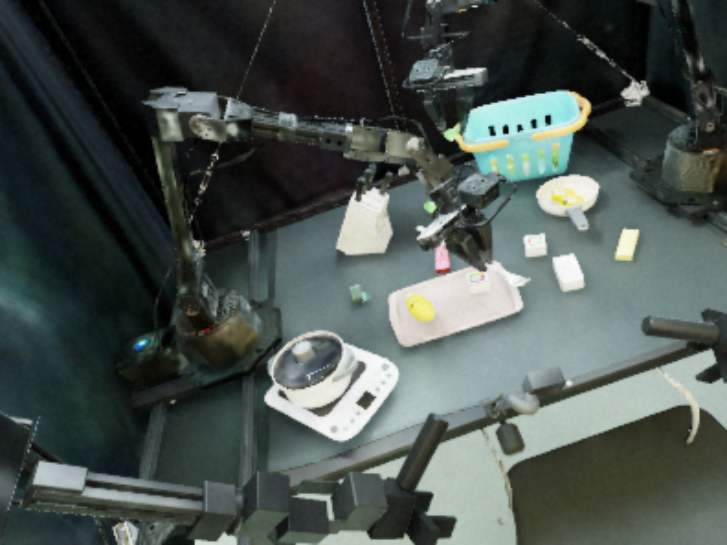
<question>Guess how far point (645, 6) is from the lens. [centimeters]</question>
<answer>113.9</answer>
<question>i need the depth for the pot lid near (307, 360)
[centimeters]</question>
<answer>74.0</answer>
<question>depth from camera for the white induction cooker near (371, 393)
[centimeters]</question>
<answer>74.2</answer>
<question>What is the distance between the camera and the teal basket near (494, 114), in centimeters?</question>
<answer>118.5</answer>
